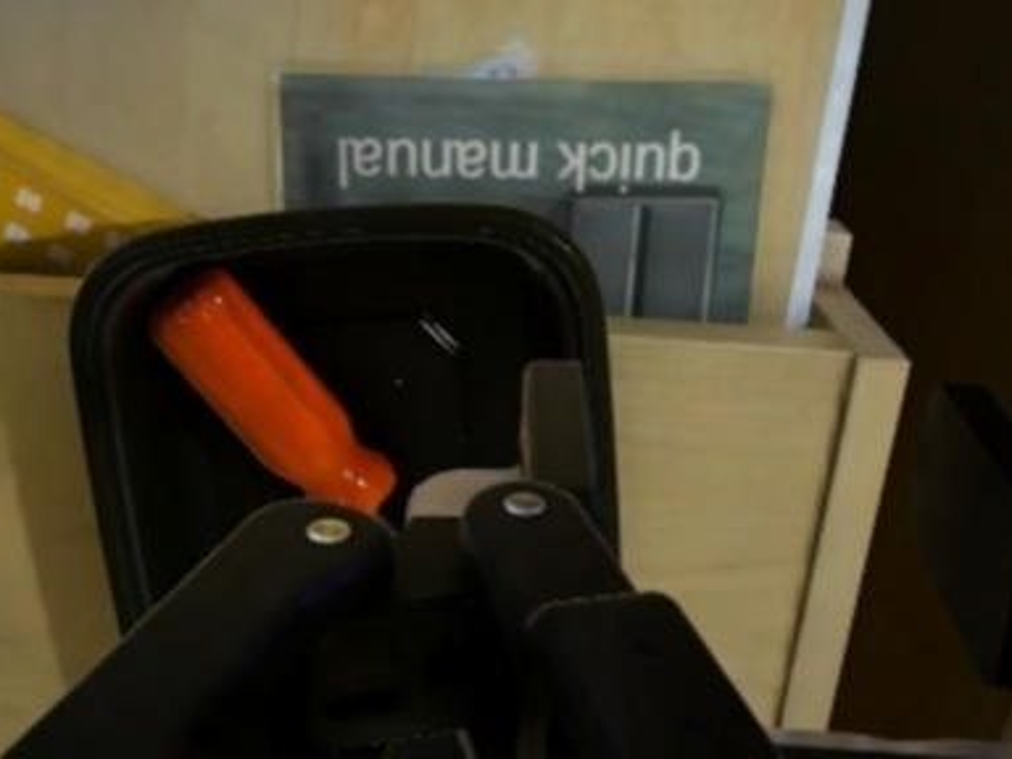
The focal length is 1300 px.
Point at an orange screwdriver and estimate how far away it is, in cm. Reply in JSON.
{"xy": [196, 317], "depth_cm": 35.8}
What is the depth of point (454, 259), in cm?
39.0
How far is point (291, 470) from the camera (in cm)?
38.2
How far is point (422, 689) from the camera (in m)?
0.12
